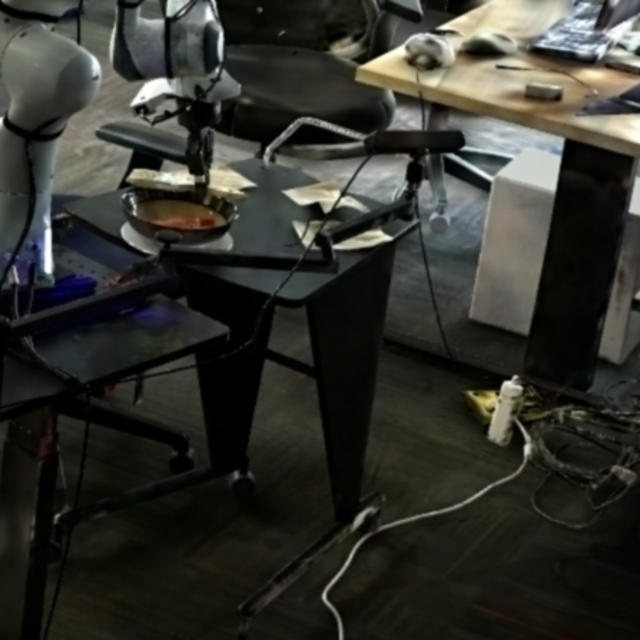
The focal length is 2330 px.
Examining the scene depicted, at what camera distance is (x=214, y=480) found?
4731mm

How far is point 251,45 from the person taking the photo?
5779 millimetres

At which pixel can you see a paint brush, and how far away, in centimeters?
[176,181], 399.8 centimeters

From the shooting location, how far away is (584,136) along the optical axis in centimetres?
475.5

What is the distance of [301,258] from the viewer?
336.5 centimetres

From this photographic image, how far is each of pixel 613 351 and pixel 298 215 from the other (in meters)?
1.53

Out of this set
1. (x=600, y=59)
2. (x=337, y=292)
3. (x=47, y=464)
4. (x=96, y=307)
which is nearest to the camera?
(x=96, y=307)

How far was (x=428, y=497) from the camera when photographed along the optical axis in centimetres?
478.5

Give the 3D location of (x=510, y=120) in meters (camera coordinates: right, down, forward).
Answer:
(0.394, -0.412, 4.814)

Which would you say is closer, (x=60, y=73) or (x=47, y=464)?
(x=60, y=73)

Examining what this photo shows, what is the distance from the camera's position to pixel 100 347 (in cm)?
347.7

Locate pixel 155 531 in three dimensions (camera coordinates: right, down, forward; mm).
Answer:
(-318, 410, 4512)

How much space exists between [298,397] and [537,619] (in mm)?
941

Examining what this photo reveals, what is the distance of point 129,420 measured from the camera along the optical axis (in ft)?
15.34

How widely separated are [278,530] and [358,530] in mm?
159

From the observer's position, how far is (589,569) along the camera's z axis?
460.4cm

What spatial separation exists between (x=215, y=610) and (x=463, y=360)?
126.1cm

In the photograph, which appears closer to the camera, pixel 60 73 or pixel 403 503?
pixel 60 73
